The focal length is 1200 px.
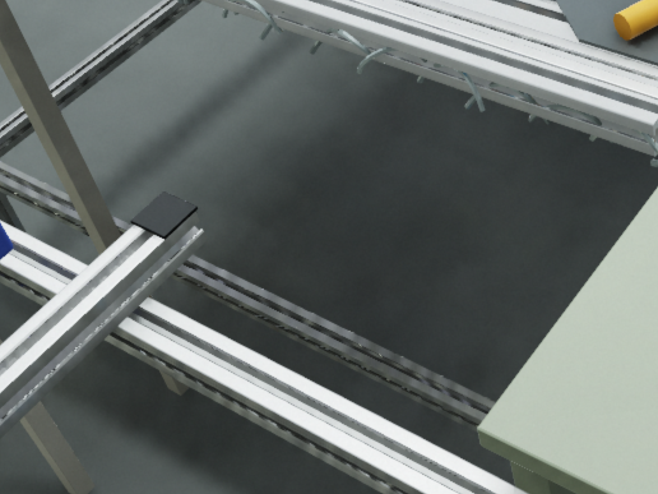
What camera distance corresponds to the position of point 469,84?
0.852 m

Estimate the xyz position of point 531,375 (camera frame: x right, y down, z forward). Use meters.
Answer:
(0.109, 0.070, 0.643)

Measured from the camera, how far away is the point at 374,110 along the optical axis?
2.058m

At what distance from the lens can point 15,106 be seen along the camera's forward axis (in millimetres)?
2276

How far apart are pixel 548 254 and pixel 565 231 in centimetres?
5.1

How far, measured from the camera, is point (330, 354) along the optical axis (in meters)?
1.477

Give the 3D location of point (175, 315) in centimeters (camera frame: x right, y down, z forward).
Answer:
(-9.7, 4.4, 80.4)

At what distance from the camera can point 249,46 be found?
226.0 centimetres

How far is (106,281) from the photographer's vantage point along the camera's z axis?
31.24 inches

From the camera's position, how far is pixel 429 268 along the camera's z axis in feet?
5.845

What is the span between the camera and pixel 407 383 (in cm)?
139.6

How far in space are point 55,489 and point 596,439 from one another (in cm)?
118.4

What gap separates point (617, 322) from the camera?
2.144ft

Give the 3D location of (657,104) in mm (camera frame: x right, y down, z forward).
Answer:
(216, -94, 770)
